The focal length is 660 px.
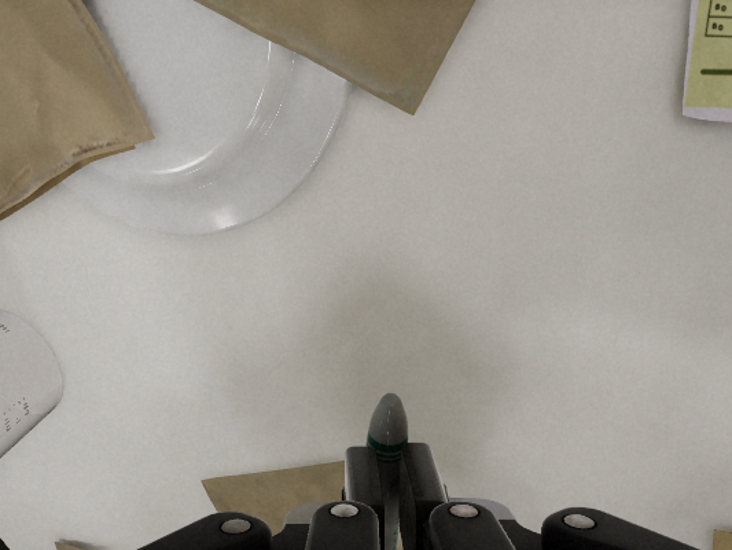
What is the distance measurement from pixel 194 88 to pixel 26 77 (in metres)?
0.083

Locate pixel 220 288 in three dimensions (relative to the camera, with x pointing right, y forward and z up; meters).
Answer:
(-0.067, 0.300, -0.006)

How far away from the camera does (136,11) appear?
0.811 feet

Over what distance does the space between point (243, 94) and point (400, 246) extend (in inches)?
3.29

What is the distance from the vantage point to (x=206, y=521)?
0.110 metres

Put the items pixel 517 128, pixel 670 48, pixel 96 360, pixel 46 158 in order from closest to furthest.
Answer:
1. pixel 670 48
2. pixel 517 128
3. pixel 46 158
4. pixel 96 360

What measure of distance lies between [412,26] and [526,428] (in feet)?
0.534

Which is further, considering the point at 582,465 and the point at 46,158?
the point at 46,158

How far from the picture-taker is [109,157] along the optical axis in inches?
10.95

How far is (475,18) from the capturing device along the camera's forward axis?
219 mm

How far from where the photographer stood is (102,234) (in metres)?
0.313

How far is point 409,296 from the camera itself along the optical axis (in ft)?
0.878

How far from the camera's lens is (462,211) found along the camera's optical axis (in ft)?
0.807

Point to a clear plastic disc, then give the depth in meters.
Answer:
(230,145), 0.255 meters

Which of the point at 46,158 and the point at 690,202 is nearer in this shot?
the point at 690,202

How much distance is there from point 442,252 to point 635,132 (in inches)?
3.11

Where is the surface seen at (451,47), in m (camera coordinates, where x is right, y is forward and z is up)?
(0.029, 0.225, 0.078)

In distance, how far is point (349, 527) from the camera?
0.359ft
